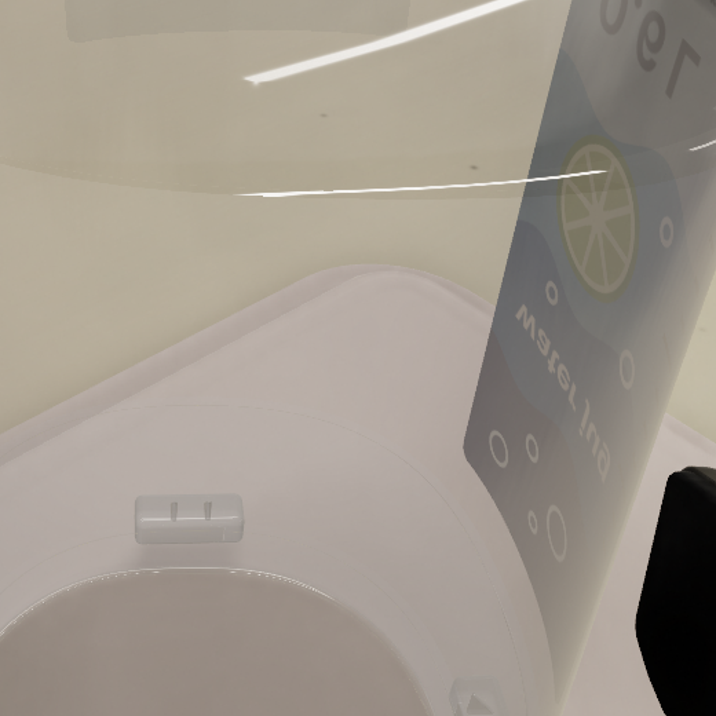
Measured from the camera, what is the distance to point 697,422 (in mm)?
262

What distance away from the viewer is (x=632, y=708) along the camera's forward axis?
18.4 centimetres

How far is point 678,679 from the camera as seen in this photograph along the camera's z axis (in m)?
0.123

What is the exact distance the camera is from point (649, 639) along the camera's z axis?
13.0cm

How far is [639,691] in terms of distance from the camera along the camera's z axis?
187 millimetres

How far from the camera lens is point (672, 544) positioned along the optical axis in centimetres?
12.5

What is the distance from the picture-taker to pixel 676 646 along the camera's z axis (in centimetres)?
12.3

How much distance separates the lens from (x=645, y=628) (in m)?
0.131
